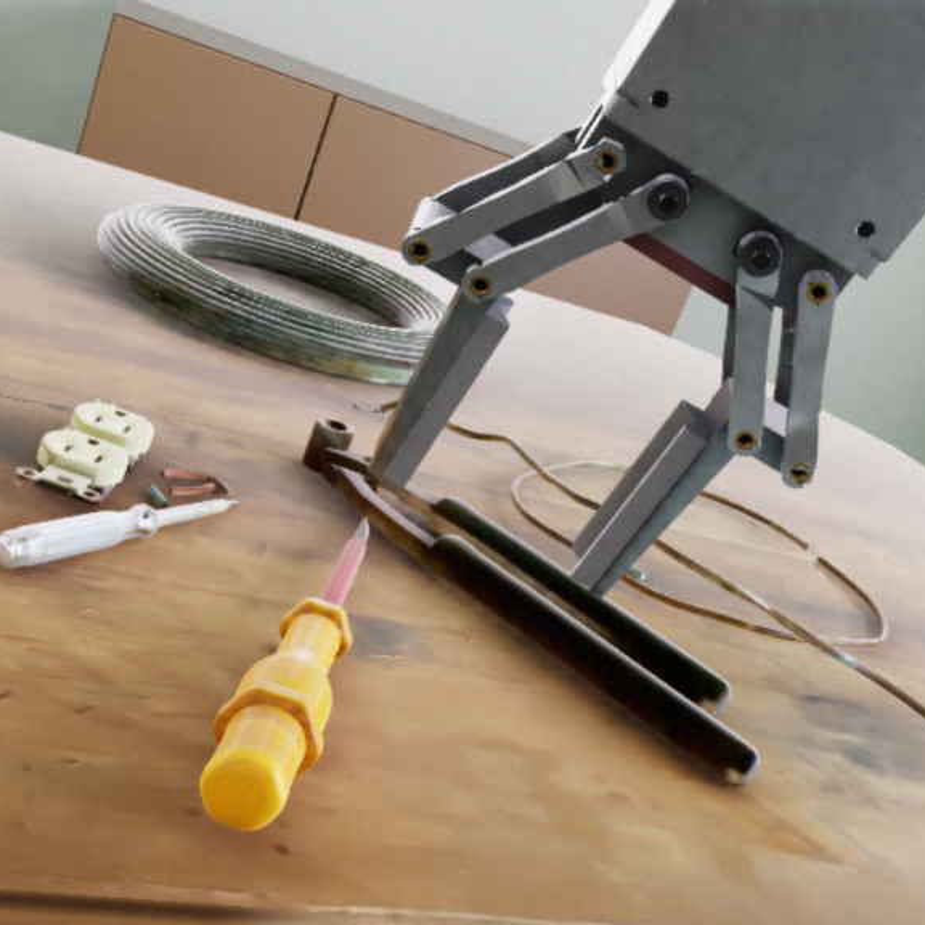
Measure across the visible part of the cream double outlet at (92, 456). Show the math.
Physical size ≈ 3.2 cm
Edges: (62, 430), (122, 483)
Size in the image = sqrt((122 - 62)^2 + (483 - 430)^2) = 80 px
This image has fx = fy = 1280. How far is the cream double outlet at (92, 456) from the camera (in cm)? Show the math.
Depth = focal length * physical size / size in the image = 1280 * 3.2 / 80 = 51.2 cm
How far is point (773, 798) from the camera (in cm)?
49.3
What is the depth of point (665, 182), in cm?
32.0
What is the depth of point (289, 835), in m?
0.368
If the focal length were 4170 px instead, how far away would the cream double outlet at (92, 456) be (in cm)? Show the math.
Depth = focal length * physical size / size in the image = 4170 * 3.2 / 80 = 166.8 cm
